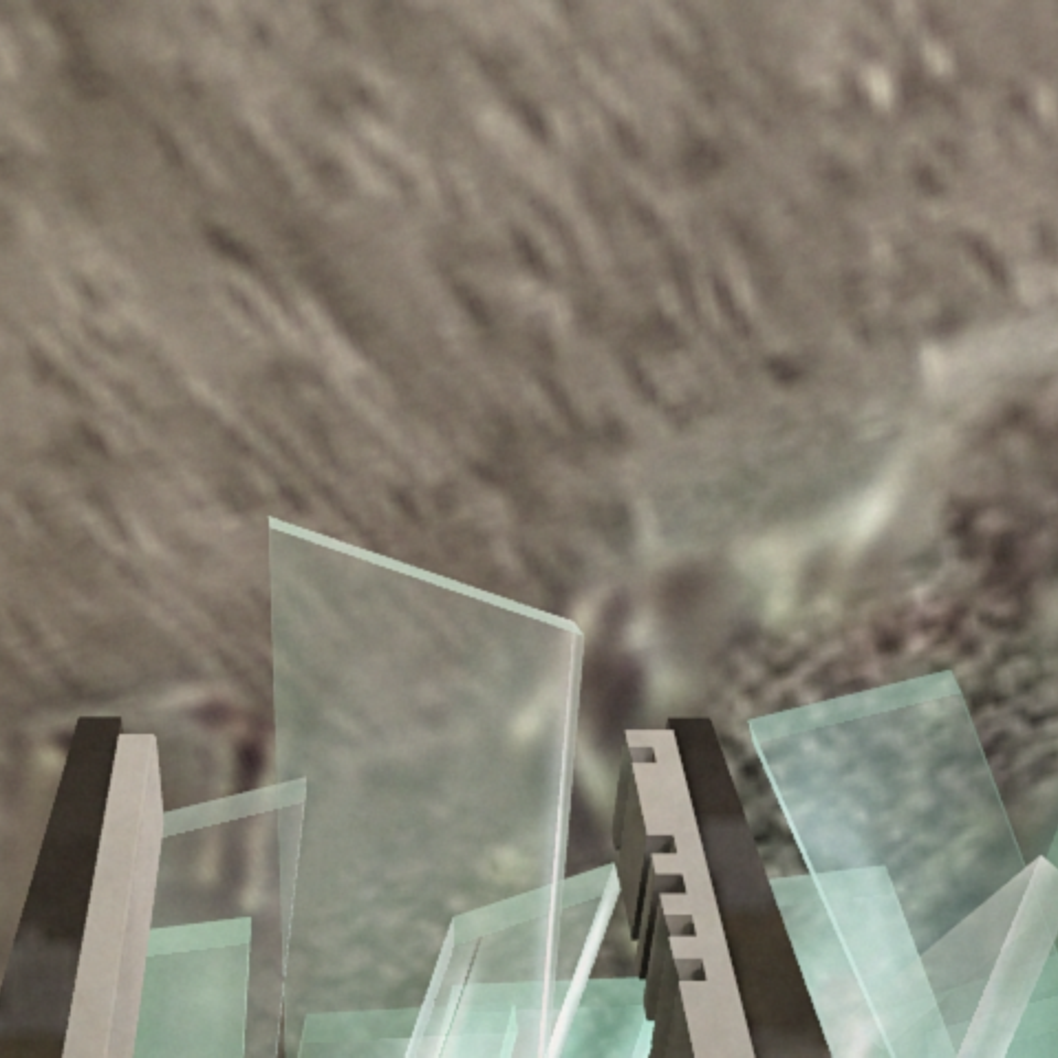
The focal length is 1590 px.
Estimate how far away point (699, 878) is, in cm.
11.9
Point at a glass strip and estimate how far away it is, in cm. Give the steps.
Position in the image: (411, 799)
Edge pixels: (277, 786), (570, 786)
Apparent size = 570 - 277 = 293 px
True size ~ 2.7 cm
Depth = focal length * true size / apparent size = 1590 * 2.7 / 293 = 14.7 cm
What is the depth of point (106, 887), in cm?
11.8
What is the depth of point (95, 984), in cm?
11.1
